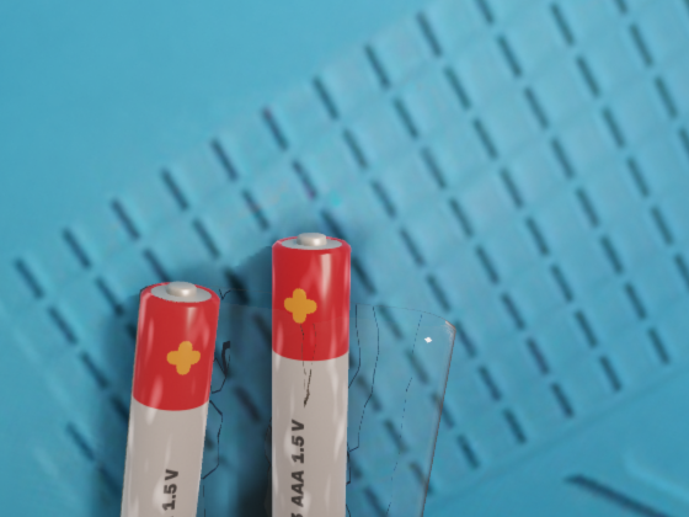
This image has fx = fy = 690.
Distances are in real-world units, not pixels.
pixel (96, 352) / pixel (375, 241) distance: 43mm
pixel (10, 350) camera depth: 95mm
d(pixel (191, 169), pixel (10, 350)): 37mm
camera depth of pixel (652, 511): 110mm
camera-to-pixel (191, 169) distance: 92mm
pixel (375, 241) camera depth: 97mm
